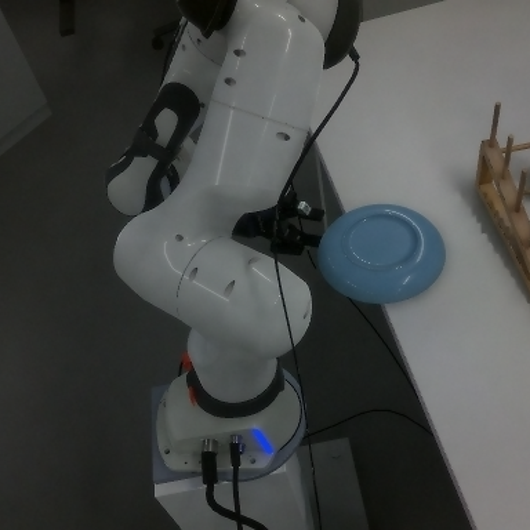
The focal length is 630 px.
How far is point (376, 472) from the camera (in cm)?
153.5
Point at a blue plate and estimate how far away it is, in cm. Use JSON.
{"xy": [391, 264], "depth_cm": 93.5}
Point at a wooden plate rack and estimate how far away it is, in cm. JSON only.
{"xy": [521, 235], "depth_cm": 90.2}
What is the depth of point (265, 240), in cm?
207.7
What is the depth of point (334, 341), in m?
1.790
